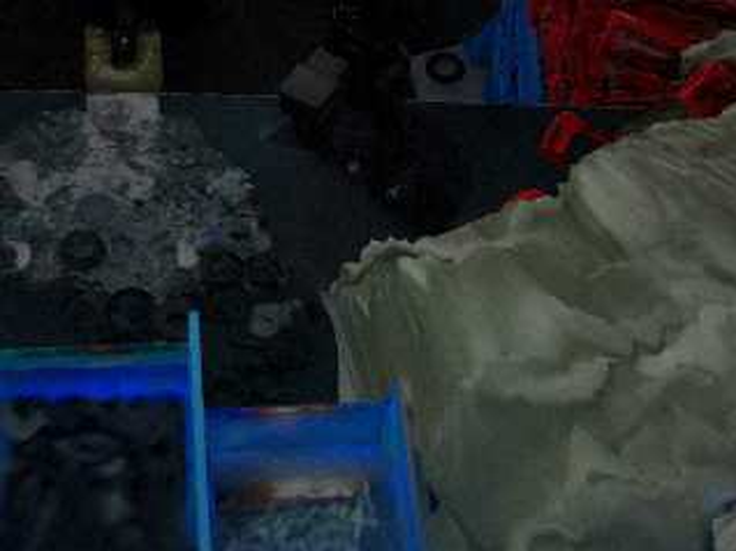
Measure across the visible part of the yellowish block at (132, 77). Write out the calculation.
True size ≈ 7.8 cm
Edges: (86, 77), (161, 77)
Size in the image = 161 - 86 = 75 px
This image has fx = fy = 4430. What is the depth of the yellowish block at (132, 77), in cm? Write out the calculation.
Distance from the camera = focal length · true size / size in the image = 4430 · 7.8 / 75 = 460.7 cm
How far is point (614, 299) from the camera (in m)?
4.25
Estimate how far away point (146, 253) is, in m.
4.48
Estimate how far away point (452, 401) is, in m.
4.17
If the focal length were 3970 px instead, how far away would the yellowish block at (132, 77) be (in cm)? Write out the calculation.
Distance from the camera = focal length · true size / size in the image = 3970 · 7.8 / 75 = 412.9 cm
